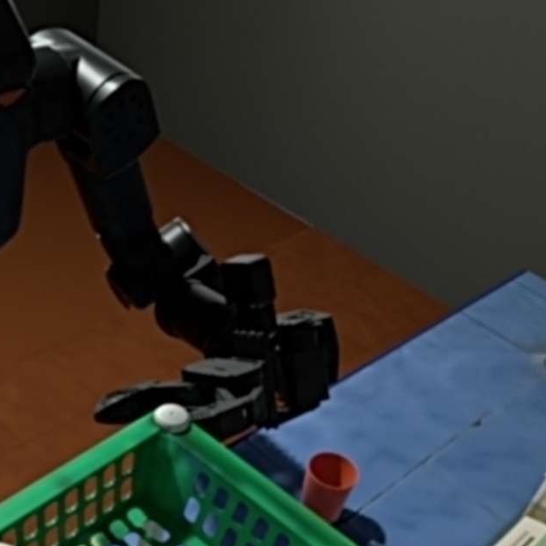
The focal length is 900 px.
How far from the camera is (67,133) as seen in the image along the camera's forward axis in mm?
957

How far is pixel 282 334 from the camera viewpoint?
0.936 metres

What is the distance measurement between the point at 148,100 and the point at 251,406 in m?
0.369

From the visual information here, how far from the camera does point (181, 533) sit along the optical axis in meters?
0.642

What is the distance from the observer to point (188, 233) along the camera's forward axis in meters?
1.206

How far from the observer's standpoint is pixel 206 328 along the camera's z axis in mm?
1064

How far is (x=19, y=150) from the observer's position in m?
0.883

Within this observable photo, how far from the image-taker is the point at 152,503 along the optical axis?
0.660 m

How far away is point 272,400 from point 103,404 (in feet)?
0.559

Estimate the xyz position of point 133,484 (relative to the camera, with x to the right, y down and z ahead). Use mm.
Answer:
(-103, 156, 650)

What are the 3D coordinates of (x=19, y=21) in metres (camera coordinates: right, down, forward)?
(-0.209, -0.206, 0.755)

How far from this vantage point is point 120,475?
0.632 m

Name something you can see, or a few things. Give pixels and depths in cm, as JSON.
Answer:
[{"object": "orange cup", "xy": [341, 478], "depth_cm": 125.3}]
